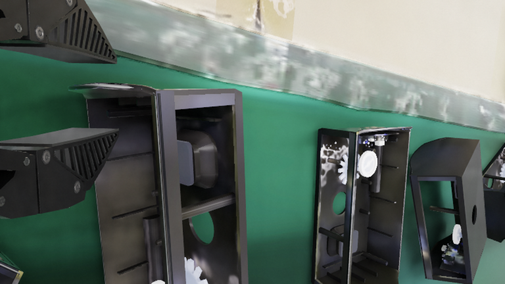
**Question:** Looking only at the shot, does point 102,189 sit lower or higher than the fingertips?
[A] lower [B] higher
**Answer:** [A] lower

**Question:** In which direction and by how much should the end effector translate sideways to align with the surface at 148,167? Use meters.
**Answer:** right 0.006 meters

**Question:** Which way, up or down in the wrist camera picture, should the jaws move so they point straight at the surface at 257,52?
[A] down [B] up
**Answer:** [B] up

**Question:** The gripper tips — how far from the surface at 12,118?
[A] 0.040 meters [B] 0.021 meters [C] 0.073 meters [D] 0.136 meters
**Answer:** [C] 0.073 meters

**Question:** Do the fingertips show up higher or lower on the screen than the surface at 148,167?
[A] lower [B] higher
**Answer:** [B] higher

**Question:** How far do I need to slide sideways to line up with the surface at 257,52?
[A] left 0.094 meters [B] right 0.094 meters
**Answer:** [B] right 0.094 meters

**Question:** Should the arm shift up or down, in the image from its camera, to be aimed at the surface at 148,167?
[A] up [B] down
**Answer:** [B] down

